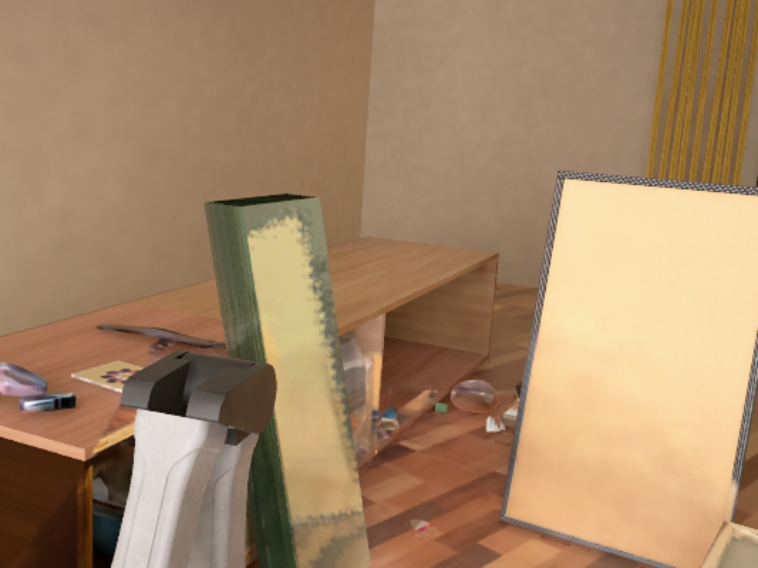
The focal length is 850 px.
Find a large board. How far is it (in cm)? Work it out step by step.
Position in the image: (642, 477)
Edges: (611, 556), (674, 180)
Span in the image = √((674 - 611)² + (556 - 180)²) = 381 px
True span ≈ 65.8 cm
Distance from the camera = focal length · true span / span in the image = 850 · 65.8 / 381 = 146.8 cm
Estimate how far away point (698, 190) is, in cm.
144.8
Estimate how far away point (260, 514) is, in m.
1.25
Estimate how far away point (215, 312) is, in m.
1.64
